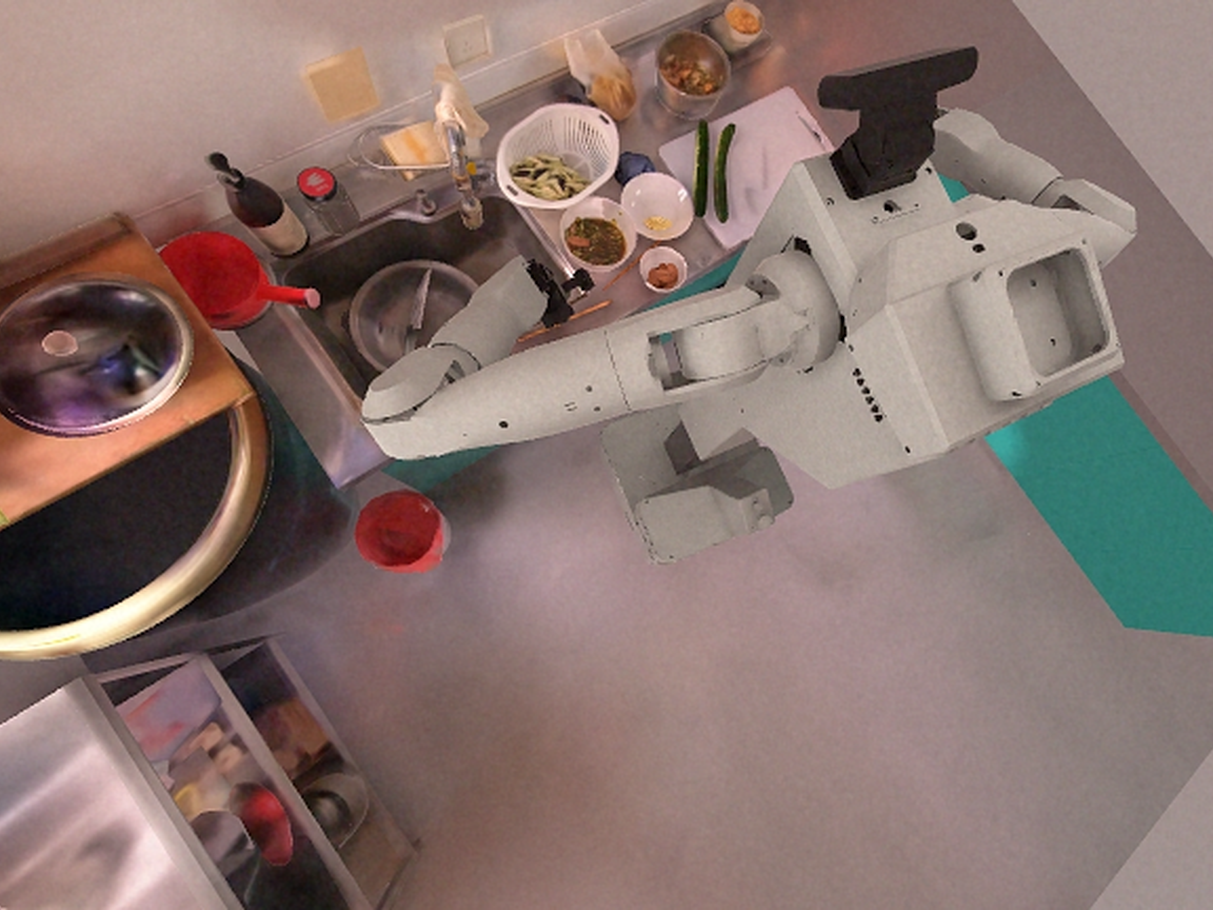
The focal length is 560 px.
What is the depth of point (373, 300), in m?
1.403
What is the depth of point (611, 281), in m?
1.367
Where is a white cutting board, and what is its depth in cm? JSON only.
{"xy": [782, 137], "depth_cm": 153.6}
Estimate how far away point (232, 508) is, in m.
0.993
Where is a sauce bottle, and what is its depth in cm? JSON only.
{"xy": [276, 224], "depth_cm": 111.9}
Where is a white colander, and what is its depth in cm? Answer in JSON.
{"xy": [571, 137], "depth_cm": 138.6}
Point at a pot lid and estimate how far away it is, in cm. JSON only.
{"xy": [60, 373], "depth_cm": 89.8}
